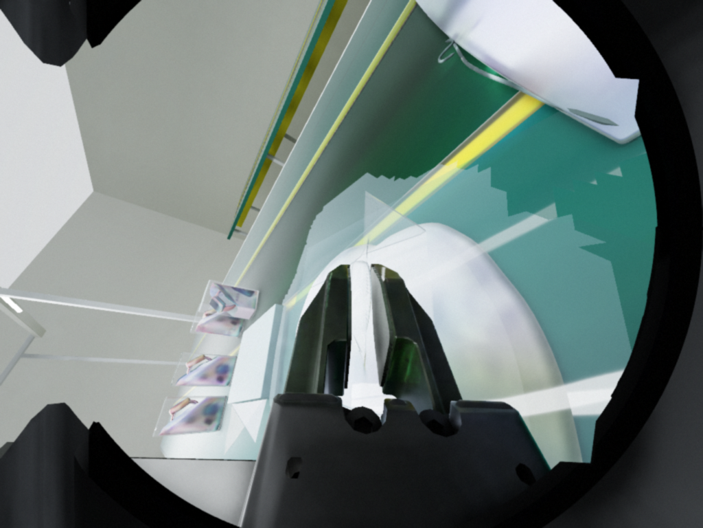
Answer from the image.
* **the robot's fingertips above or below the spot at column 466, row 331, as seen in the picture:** above
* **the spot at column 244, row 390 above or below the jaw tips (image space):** below
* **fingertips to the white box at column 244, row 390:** 39 cm
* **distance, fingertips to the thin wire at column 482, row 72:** 21 cm
